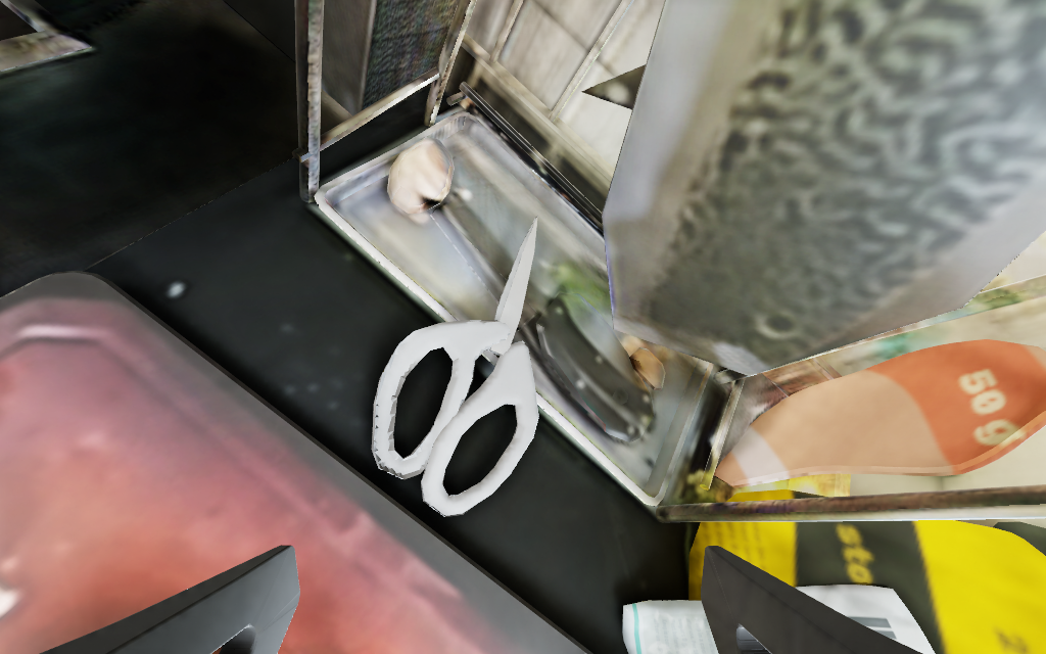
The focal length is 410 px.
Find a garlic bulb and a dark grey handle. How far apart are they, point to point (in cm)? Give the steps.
Garlic bulb: pixel (422, 168), depth ≈ 27.0 cm
Dark grey handle: pixel (571, 317), depth ≈ 30.2 cm
Offset in the image plane ≈ 14.1 cm
Depth offset = 30.2 - 27.0 = 3.2 cm
Straight-line distance = sqrt(offset in the image plane^2 + depth offset^2) = sqrt(14.1^2 + 3.2^2) = 14.5 cm
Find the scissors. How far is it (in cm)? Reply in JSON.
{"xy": [447, 427], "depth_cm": 22.2}
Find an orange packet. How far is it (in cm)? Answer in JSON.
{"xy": [982, 385], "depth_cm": 19.1}
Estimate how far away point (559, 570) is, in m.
0.235
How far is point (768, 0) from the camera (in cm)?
10.0
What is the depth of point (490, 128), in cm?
34.7
